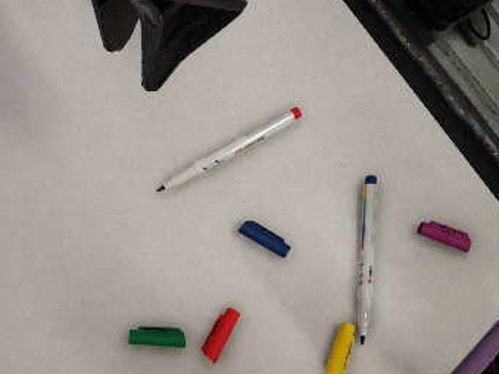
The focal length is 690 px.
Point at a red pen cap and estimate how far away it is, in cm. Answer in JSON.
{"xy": [215, 349], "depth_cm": 50.4}
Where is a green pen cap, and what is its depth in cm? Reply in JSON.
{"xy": [142, 336], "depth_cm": 50.2}
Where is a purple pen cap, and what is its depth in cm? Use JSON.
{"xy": [461, 240], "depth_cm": 54.6}
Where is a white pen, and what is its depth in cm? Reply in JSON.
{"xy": [255, 137], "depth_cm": 55.1}
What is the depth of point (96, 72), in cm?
56.3
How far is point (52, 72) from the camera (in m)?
0.559
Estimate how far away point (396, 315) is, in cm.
53.7
